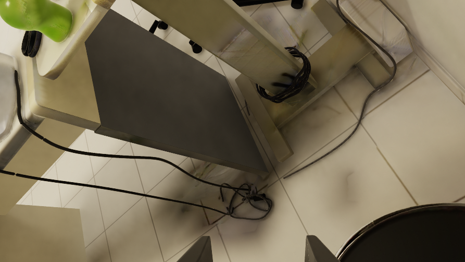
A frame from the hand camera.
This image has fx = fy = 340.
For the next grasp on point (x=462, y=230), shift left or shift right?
Right.
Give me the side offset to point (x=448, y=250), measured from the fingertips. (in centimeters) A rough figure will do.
Right by 26 centimeters.
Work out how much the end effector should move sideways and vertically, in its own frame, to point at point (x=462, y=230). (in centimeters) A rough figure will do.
Right by 28 centimeters, then down by 22 centimeters.
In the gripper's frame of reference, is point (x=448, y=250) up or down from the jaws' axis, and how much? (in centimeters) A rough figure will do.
Down by 24 centimeters.
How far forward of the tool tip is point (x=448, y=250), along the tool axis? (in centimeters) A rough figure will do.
27 centimeters.
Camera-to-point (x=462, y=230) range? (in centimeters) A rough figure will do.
45 centimeters.
